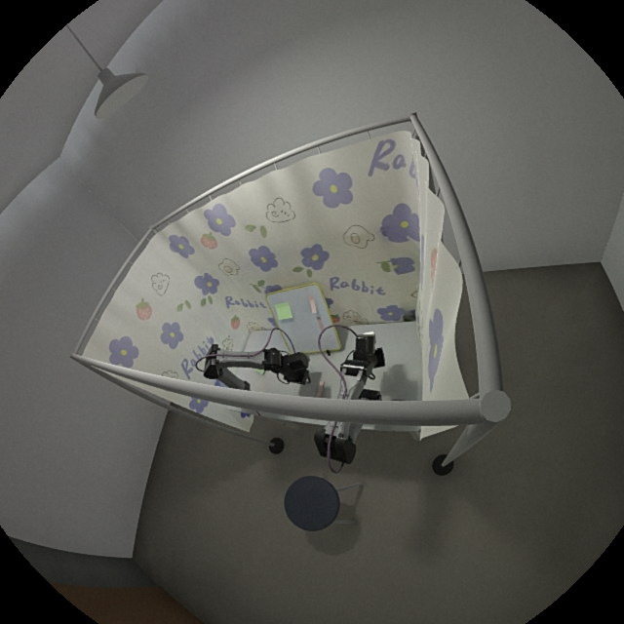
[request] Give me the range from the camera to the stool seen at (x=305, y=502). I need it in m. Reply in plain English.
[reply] The camera sees the stool seen at (x=305, y=502) at a depth of 1.11 meters.
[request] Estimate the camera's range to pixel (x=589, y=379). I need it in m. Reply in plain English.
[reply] Pixel (x=589, y=379) is at a depth of 1.01 meters.
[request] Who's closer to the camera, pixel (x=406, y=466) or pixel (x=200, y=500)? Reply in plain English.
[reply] Depth-wise, of pixel (x=406, y=466) and pixel (x=200, y=500), the nearer is pixel (x=406, y=466).
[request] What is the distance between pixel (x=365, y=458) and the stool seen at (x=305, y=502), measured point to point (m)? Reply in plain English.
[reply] The 3D distance between pixel (x=365, y=458) and the stool seen at (x=305, y=502) comes to 0.57 meters.
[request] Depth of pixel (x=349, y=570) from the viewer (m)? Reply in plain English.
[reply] The estimated depth of pixel (x=349, y=570) from the camera is 1.07 meters.
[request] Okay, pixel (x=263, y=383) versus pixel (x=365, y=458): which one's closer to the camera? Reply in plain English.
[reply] Weighing pixel (x=263, y=383) against pixel (x=365, y=458) for camera distance, the nearer is pixel (x=263, y=383).
